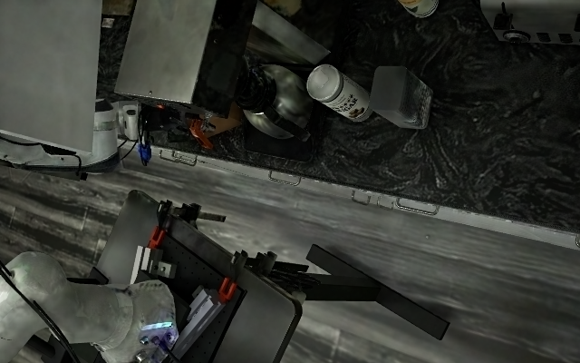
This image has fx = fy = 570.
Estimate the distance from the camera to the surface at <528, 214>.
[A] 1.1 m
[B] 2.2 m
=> [A] 1.1 m
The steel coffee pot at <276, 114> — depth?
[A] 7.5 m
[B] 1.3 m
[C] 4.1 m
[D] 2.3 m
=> [B] 1.3 m
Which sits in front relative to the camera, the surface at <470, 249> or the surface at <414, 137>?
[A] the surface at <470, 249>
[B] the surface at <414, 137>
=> [B] the surface at <414, 137>
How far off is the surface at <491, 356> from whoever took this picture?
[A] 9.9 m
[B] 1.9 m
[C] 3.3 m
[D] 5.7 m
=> [B] 1.9 m
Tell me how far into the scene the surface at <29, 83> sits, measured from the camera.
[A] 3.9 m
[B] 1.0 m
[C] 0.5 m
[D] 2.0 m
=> [B] 1.0 m
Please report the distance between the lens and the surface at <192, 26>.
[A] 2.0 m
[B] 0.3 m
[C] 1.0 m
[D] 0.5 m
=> [C] 1.0 m
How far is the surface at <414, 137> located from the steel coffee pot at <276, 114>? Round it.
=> 0.3 m
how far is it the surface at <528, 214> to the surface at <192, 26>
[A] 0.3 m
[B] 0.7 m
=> [B] 0.7 m
